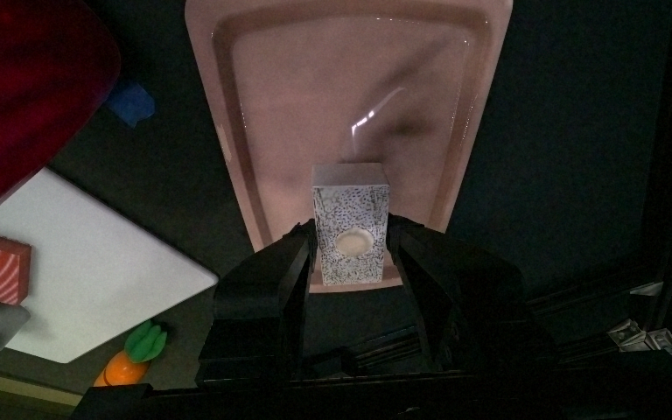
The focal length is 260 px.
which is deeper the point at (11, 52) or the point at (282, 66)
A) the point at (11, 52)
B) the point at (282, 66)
B) the point at (282, 66)
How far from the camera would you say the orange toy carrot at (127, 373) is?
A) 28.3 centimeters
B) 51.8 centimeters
A) 28.3 centimeters
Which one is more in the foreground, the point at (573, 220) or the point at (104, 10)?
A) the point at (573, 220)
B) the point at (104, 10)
B) the point at (104, 10)
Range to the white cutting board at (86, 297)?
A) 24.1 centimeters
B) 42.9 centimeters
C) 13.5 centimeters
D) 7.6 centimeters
A) 24.1 centimeters
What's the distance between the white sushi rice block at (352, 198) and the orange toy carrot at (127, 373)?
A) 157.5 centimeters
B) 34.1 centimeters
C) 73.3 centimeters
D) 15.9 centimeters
B) 34.1 centimeters
